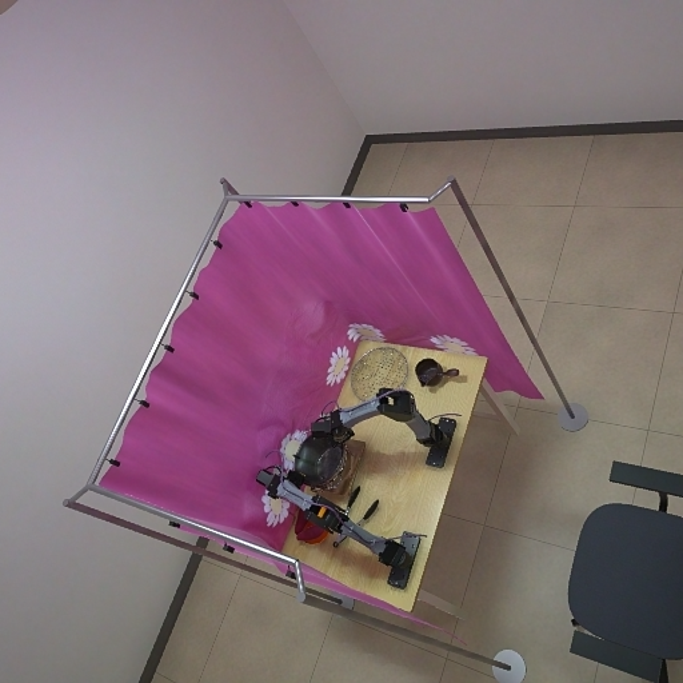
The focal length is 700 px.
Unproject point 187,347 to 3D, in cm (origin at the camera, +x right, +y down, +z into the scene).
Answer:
(-49.5, 1.9, 223.9)

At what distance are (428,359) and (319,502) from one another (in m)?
0.796

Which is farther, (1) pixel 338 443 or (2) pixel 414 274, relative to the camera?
(1) pixel 338 443

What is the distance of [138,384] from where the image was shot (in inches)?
82.37

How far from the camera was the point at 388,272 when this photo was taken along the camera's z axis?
242.7 centimetres

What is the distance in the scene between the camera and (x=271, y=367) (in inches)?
101.43

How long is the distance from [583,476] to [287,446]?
4.450 ft

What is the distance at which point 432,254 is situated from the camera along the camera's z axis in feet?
7.167

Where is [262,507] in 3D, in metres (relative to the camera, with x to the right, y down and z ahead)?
(-0.298, 0.624, 2.621)

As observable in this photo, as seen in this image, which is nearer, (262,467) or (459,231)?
(262,467)

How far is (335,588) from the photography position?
1884 millimetres

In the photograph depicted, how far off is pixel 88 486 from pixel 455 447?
134.3cm

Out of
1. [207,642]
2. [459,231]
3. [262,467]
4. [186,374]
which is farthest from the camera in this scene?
[459,231]

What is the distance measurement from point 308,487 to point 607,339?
1628 mm

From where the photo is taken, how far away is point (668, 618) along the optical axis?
232.6cm

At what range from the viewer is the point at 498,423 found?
3433 mm

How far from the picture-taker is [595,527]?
2558 mm
